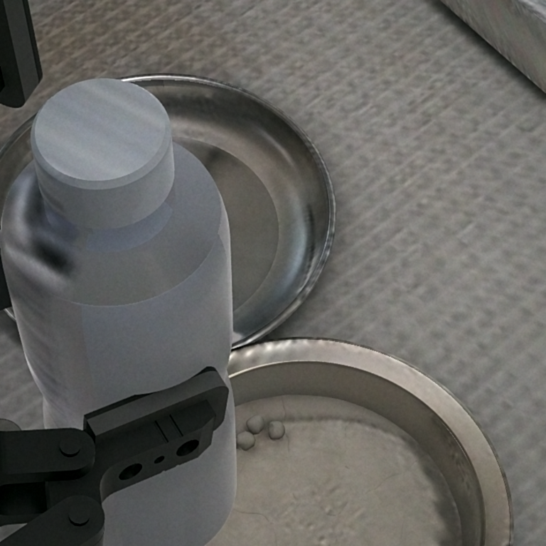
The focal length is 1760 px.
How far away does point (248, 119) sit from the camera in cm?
71.7

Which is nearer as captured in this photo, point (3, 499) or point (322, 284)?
point (3, 499)

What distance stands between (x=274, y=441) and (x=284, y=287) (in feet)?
0.266

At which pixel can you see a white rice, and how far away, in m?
(293,532), 0.595 m

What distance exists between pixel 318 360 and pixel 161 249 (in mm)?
219

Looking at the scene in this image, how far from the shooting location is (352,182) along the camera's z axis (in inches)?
27.86

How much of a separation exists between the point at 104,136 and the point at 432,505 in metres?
0.258

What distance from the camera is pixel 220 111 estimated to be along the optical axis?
0.721m

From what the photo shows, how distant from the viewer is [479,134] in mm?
721

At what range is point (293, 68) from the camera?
2.431ft

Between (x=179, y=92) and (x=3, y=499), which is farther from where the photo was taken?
(x=179, y=92)

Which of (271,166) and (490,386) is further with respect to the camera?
(271,166)

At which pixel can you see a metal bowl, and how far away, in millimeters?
[461,463], 600 millimeters

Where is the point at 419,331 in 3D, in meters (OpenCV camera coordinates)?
(0.056, 0.022, 0.668)

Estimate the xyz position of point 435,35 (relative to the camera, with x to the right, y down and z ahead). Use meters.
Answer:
(0.069, -0.102, 0.750)

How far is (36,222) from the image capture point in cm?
41.0

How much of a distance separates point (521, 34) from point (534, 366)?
14.5cm

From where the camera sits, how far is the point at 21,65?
320mm

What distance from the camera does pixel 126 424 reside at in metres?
0.429
